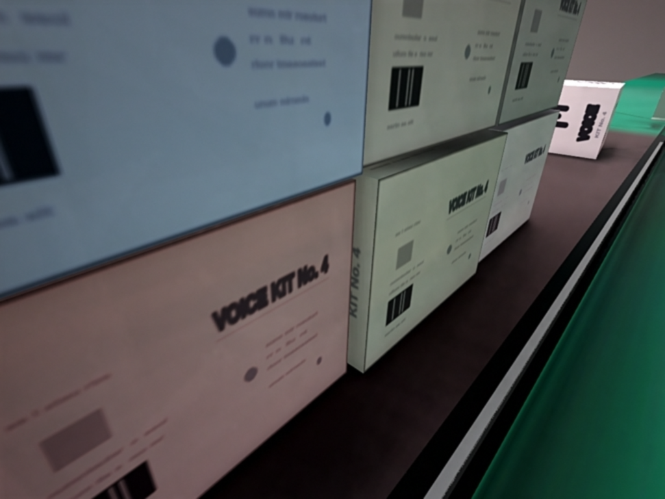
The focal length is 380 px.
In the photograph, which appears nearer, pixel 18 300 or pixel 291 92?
pixel 18 300

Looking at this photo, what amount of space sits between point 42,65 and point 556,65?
0.354 meters

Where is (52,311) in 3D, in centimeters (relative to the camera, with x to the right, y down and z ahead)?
(-6.4, 1.4, 8.7)

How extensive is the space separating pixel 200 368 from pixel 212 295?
26 millimetres

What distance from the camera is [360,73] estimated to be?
0.439ft

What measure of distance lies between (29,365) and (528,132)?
13.04 inches

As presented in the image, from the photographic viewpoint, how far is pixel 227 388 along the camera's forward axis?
13.9cm

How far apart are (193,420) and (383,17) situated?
15.9cm

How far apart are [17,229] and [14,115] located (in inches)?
0.84

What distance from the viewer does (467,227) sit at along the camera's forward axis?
25.2cm

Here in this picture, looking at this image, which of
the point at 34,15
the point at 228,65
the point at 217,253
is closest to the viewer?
the point at 34,15

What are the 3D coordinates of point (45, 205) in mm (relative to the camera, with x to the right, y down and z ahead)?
(-58, -9, 76)

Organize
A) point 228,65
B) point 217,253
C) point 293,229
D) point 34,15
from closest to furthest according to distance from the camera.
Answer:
point 34,15, point 228,65, point 217,253, point 293,229

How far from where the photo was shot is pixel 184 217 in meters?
0.100

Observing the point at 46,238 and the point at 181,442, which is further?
the point at 181,442

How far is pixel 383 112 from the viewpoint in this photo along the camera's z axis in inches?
6.21

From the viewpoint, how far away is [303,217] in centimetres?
14.0

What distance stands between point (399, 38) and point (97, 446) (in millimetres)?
172

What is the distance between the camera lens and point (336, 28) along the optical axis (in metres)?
0.118

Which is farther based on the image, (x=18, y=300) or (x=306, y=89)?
(x=306, y=89)

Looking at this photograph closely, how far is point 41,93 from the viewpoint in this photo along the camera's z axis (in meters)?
0.070

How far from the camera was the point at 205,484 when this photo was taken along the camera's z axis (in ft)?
0.486

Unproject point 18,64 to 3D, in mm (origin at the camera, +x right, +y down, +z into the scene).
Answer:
(-55, -32, 66)
